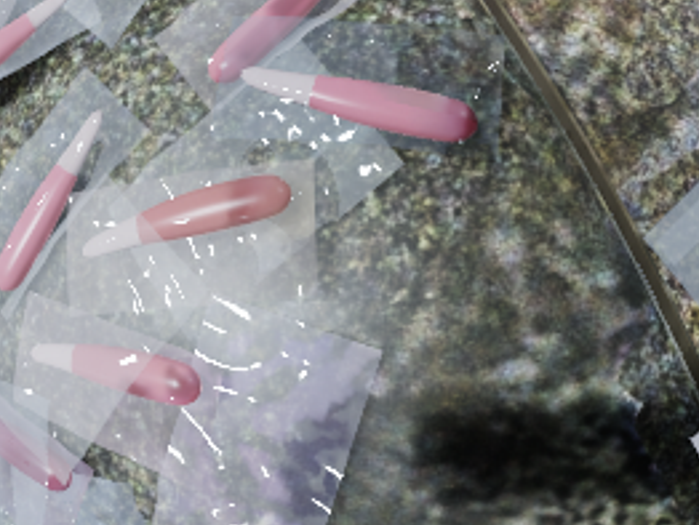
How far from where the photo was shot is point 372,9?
0.244 m

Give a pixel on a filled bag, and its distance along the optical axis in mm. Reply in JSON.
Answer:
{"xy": [289, 75], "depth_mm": 219}

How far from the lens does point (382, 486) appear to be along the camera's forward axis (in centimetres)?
22.4

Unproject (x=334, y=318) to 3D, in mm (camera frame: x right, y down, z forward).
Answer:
(-6, 23, 234)

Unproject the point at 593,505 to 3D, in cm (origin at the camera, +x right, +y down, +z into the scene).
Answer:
(10.1, 10.3, 21.0)

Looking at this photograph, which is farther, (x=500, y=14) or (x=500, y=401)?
(x=500, y=14)

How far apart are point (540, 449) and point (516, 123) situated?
13.8cm

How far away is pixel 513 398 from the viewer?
0.720ft

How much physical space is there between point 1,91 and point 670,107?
34.7 cm

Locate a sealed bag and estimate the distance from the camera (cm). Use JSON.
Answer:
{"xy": [44, 3], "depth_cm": 24.6}

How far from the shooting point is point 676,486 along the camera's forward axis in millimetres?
204

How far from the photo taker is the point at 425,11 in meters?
0.240

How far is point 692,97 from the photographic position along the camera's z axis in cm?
21.9

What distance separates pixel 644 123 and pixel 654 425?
0.436ft

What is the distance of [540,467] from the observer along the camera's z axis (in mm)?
215

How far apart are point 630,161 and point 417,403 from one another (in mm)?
139

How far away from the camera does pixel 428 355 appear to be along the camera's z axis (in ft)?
0.743

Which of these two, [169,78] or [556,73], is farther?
[169,78]
